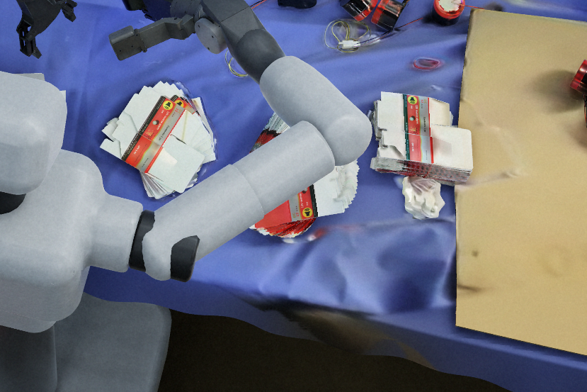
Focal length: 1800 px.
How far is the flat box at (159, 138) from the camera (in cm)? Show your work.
True span ≈ 15.6 cm
Edges: (120, 115), (201, 162)
Span in the image = √((201 - 120)² + (162 - 115)²) = 94 px
Distance from the camera = focal length × true span / span in the image = 1800 × 15.6 / 94 = 298.7 cm
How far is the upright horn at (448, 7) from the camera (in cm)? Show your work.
True span ≈ 5.3 cm
Edges: (433, 1), (462, 13)
Span in the image = √((462 - 433)² + (13 - 1)²) = 31 px
Distance from the camera = focal length × true span / span in the image = 1800 × 5.3 / 31 = 307.7 cm
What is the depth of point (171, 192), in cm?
294.3
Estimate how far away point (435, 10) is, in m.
3.08
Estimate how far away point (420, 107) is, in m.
2.99
